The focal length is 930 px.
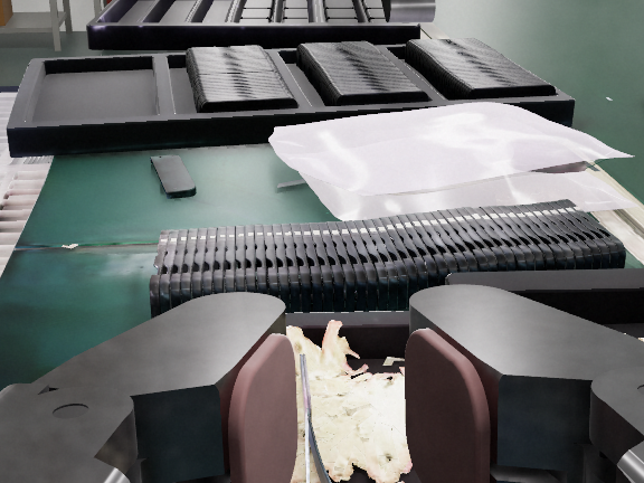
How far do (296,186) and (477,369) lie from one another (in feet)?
1.58

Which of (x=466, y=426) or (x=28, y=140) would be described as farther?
(x=28, y=140)

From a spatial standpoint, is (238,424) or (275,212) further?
(275,212)

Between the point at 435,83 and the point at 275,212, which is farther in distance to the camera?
the point at 435,83

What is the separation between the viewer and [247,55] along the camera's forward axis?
0.84 meters

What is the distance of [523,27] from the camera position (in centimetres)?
114.5

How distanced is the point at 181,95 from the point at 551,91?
30.9 cm

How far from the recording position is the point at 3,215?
91.2 cm

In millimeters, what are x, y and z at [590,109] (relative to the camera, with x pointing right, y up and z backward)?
(236, 116, -817)

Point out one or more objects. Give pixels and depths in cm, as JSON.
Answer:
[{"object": "translucent bag", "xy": [409, 143], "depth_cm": 58.8}, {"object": "dark curved plate", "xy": [492, 258], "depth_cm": 47.6}, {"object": "small flat rectangular block", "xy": [176, 168], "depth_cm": 64.1}]

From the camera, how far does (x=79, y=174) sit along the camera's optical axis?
0.64m

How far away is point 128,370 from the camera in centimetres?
14.6

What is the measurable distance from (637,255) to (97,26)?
66.3 centimetres

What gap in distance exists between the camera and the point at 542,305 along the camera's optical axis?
171mm

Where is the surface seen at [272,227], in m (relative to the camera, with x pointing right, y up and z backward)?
(-0.027, 0.008, -0.509)

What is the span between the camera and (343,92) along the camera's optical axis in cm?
72.6

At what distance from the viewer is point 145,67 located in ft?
2.88

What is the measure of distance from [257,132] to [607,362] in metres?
0.57
